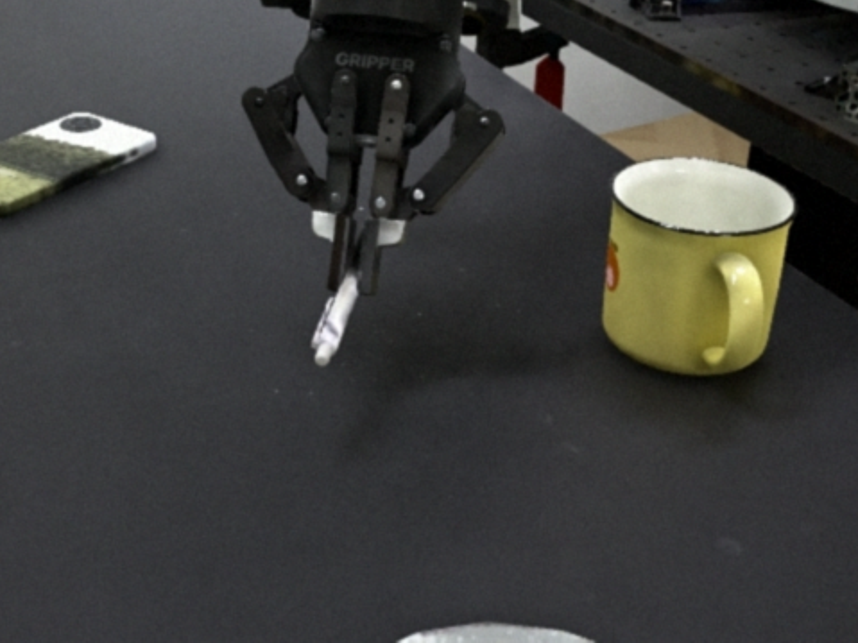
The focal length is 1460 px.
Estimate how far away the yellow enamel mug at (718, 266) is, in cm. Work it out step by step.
Real size ~ 8.6 cm
Edge pixels: (607, 261), (780, 270)
Apparent size = sqrt((780 - 607)**2 + (270 - 261)**2) = 173 px
Depth = focal length * real size / apparent size = 1460 * 8.6 / 173 = 72.6 cm
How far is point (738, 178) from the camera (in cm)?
77.7
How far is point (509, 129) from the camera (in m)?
1.05
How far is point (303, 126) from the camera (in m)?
1.05
